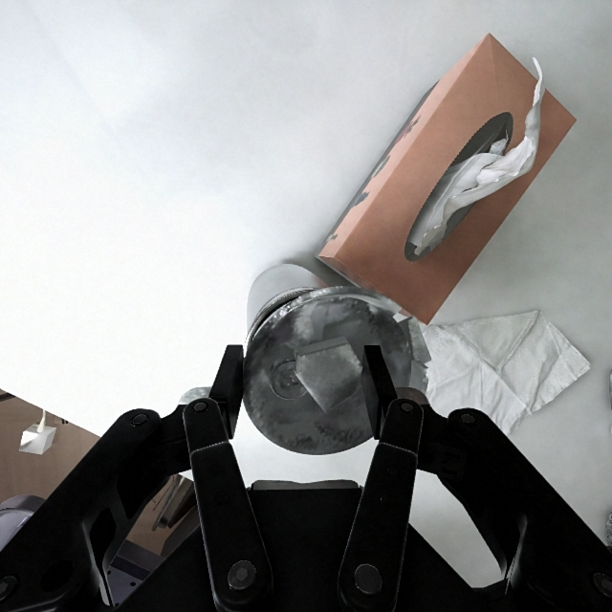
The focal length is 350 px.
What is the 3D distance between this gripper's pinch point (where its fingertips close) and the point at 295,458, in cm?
35.9

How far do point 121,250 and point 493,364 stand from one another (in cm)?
50.1

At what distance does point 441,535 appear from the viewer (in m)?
0.53

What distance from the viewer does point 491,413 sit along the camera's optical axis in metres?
0.50

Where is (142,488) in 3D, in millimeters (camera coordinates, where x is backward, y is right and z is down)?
(-116, -54, 60)

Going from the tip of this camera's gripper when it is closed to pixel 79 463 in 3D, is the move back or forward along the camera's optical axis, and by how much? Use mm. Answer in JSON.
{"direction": "back", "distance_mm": 70}

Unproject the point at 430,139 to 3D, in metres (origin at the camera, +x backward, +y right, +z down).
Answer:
(-0.309, 0.110, -0.147)

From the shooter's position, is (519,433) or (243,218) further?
(519,433)

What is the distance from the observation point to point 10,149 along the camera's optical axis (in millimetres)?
376

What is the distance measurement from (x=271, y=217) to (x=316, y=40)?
20.3 cm

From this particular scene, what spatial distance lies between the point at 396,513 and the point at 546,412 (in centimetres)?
55.7

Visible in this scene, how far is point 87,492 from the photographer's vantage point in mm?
90

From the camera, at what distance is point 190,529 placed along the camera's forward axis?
1.13 metres

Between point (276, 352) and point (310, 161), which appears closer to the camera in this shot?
point (276, 352)

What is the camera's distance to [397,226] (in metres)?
0.32

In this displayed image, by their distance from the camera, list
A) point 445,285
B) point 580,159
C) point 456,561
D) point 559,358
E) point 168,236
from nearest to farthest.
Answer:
1. point 445,285
2. point 168,236
3. point 580,159
4. point 559,358
5. point 456,561

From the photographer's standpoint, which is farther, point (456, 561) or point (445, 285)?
point (456, 561)

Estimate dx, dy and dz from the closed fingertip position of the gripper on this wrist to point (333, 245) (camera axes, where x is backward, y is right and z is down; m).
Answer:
(-0.186, 0.029, -0.087)

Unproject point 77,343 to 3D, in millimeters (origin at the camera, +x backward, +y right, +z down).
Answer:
(-417, -272, 45)

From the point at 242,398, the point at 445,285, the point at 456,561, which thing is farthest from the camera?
the point at 456,561

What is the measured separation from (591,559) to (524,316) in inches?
18.61

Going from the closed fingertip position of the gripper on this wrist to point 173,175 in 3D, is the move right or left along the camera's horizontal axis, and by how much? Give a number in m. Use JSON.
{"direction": "left", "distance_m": 0.150}

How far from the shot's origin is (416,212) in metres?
0.32

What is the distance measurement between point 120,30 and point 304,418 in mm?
446

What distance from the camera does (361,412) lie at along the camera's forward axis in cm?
17.6

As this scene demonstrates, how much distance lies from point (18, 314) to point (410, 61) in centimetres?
54.3

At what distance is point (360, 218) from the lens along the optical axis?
0.32m
